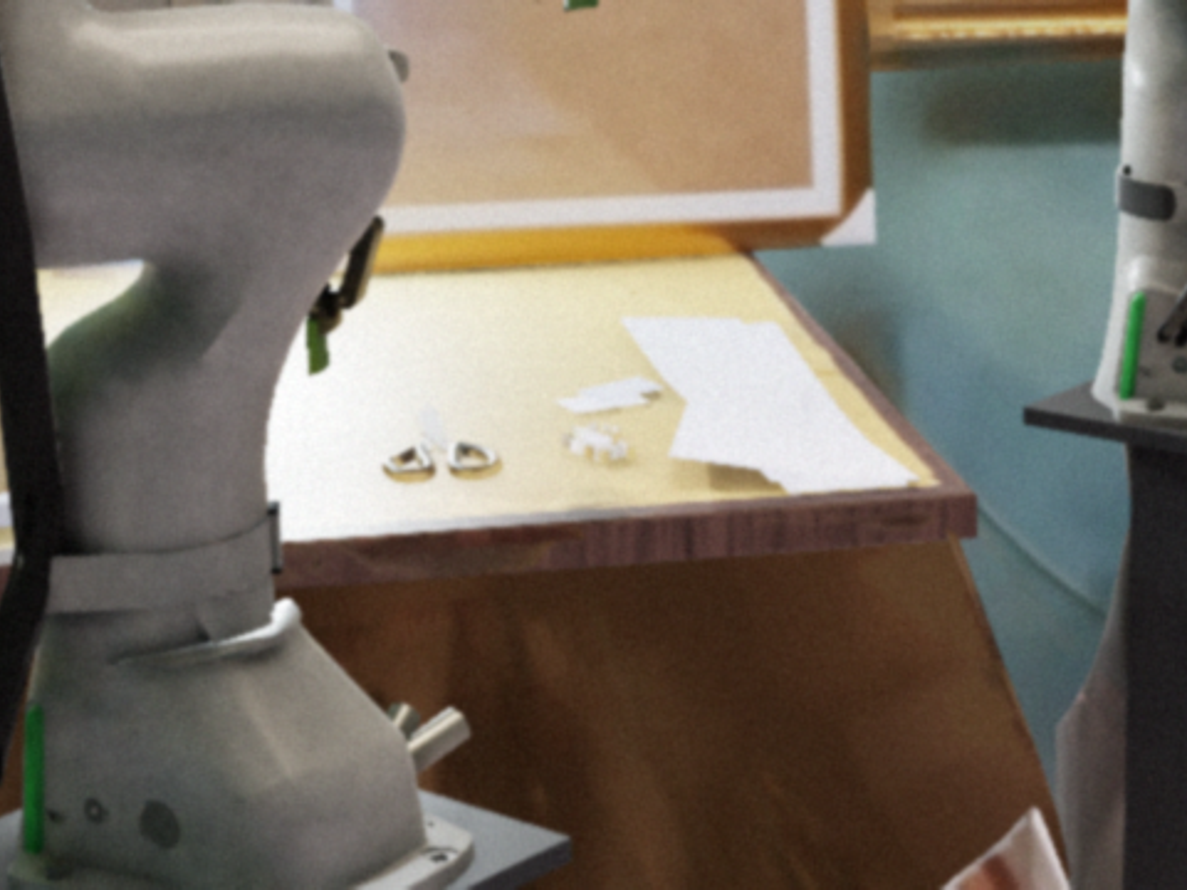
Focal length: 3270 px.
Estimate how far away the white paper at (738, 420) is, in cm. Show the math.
True size ~ 8.0 cm
Opposite edges: (680, 420), (800, 420)
Apparent size = 800 - 680 = 120 px
Distance from the camera = focal length * true size / apparent size = 3270 * 8.0 / 120 = 218.0 cm
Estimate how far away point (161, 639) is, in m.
1.466
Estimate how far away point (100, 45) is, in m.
1.411
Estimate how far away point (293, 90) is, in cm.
143.0
